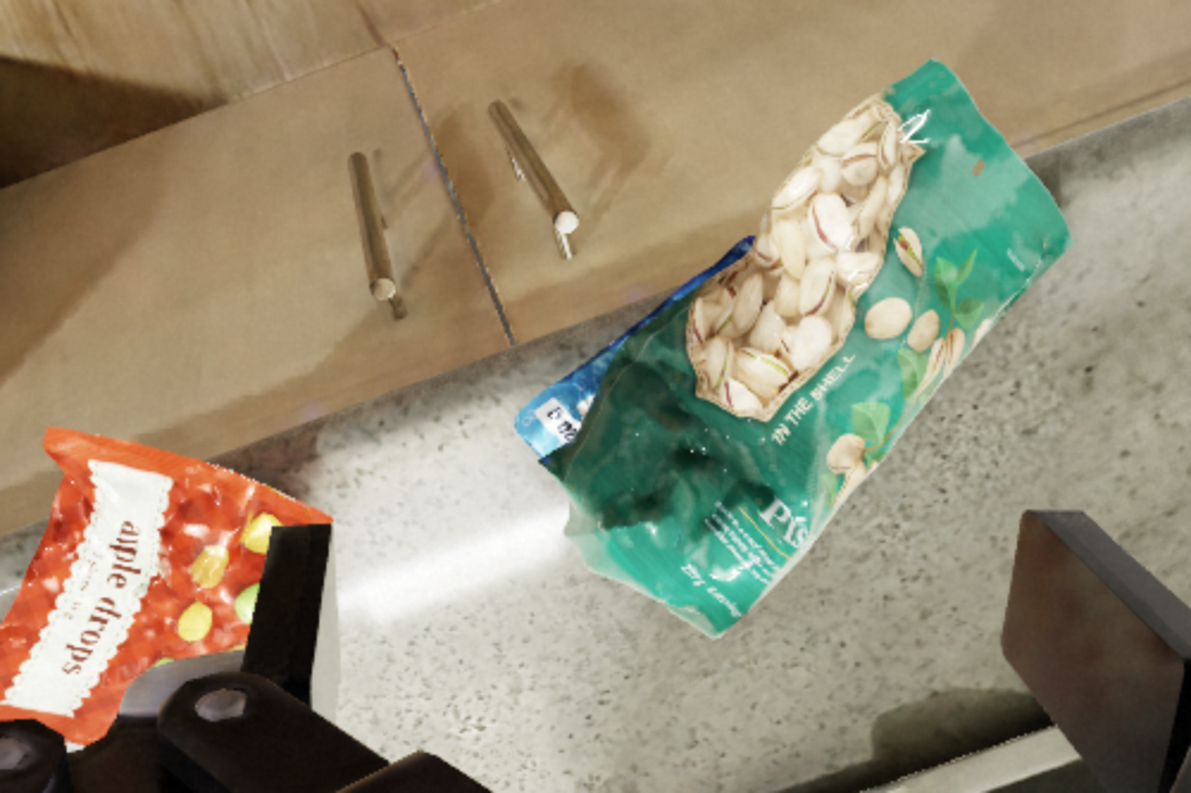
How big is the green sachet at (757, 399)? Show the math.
Physical size: about 19.3 cm
Opposite edges: (598, 573), (1002, 135)
Apparent size = sqrt((1002 - 598)^2 + (573 - 135)^2) = 596 px
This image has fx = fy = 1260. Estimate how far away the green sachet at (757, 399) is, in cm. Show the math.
Distance = focal length * physical size / apparent size = 1260 * 19.3 / 596 = 40.8 cm
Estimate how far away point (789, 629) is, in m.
0.53
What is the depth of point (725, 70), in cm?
76.6
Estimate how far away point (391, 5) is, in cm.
121.2
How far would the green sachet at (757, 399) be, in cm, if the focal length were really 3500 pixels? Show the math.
Distance = focal length * physical size / apparent size = 3500 * 19.3 / 596 = 113.3 cm
